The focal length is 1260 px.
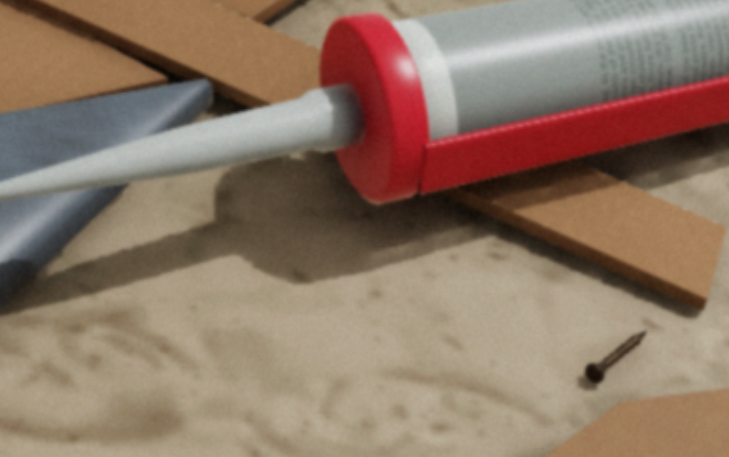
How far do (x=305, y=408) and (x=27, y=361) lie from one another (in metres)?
0.08

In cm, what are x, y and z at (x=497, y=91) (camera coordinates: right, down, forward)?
(3.8, -3.9, 36.1)

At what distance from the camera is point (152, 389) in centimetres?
34.4

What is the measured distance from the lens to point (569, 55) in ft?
1.21

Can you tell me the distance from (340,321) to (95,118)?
0.10 m

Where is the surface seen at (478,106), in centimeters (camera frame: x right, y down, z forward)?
(3.3, -3.5, 36.0)

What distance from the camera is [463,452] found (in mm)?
332

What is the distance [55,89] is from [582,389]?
19.9 centimetres

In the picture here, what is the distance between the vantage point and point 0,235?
1.189 ft

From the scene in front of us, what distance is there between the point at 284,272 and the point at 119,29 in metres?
0.12

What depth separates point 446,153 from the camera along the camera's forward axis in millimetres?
356

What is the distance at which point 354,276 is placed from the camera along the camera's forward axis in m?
0.38

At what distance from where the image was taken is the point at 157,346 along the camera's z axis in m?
0.35

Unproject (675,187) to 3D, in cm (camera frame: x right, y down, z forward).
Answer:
(10.2, -1.4, 41.0)

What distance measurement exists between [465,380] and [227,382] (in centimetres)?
6.5

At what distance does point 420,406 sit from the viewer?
34.2 cm

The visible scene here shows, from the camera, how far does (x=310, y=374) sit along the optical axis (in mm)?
349
